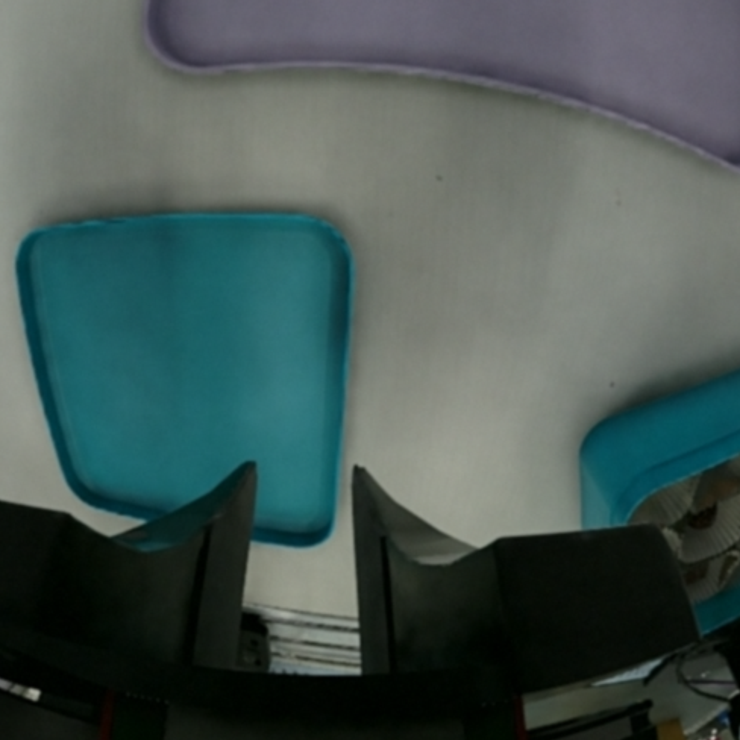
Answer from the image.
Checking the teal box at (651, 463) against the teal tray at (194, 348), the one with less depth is the teal box.
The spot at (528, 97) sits 15.3 cm from the camera.
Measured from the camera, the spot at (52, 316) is 19.7 cm away.
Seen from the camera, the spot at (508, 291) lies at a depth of 18.8 cm.
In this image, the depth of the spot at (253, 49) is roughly 14.5 cm.
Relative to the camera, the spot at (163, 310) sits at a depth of 19.5 cm.
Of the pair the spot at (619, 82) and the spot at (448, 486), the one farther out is the spot at (448, 486).
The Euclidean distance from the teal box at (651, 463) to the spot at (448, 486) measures 11.0 cm.
